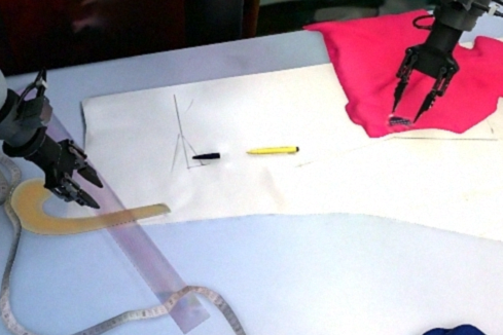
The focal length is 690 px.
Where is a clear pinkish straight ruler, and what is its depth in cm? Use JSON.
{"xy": [137, 236], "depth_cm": 119.8}
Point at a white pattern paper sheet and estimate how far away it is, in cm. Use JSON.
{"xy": [165, 120], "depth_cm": 134.5}
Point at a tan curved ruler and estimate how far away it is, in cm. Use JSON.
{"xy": [31, 202], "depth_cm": 124.5}
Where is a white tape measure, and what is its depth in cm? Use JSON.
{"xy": [224, 307], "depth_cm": 111.4}
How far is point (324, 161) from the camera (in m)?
1.277
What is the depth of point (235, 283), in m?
1.146
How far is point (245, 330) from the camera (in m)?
1.098
